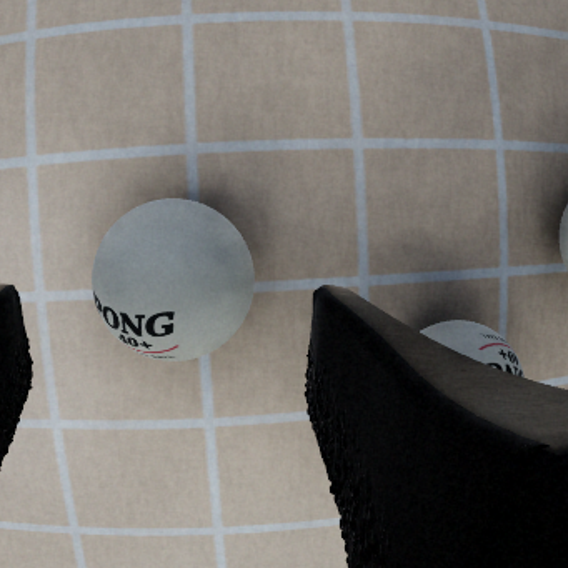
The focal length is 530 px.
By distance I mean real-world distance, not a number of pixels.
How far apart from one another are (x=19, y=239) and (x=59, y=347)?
0.034 metres

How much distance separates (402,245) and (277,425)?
0.065 metres

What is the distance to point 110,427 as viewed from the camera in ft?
0.493

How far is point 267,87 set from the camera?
0.144 meters

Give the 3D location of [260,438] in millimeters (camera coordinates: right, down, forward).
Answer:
(-6, 47, 157)

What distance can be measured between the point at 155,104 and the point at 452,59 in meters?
0.093

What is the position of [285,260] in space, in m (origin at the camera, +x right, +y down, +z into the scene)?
(0.000, -0.007, 0.151)

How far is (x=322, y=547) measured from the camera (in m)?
0.165

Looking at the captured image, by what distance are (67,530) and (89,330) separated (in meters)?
0.071

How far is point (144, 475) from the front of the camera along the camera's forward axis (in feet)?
0.504

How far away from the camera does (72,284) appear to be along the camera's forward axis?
143 mm

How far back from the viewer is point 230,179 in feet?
0.479

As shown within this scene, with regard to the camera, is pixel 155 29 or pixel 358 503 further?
pixel 155 29

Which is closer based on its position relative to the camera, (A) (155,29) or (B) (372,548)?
(B) (372,548)

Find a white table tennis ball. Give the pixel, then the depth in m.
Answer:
[175,275], 0.108 m

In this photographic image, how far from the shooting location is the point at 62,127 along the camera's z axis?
137mm

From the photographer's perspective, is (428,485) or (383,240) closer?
(428,485)

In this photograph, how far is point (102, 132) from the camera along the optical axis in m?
0.139
